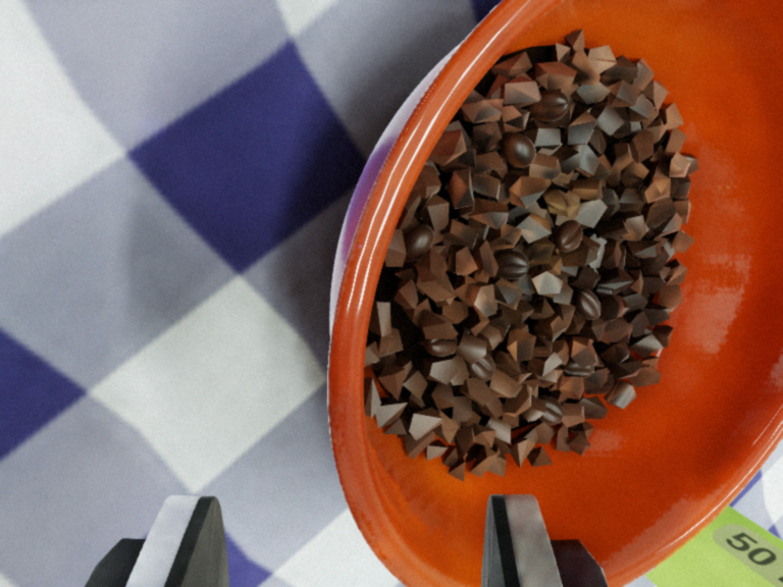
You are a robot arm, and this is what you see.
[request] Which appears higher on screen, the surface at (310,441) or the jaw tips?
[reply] the surface at (310,441)
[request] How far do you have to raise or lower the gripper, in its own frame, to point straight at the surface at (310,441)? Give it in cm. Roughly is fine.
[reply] 4 centimeters down
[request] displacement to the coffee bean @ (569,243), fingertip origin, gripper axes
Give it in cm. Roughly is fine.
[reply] 5 centimeters to the right / 1 centimeter up / 9 centimeters forward
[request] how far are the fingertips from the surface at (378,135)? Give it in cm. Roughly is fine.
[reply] 10 centimeters
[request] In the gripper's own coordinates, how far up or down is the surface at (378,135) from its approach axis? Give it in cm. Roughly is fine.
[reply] 4 centimeters up
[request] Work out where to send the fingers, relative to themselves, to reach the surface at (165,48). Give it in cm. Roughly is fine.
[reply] 4 centimeters to the left / 6 centimeters up / 7 centimeters forward
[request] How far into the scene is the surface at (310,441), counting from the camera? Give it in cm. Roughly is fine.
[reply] 20 centimeters
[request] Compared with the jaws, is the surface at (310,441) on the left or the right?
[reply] left
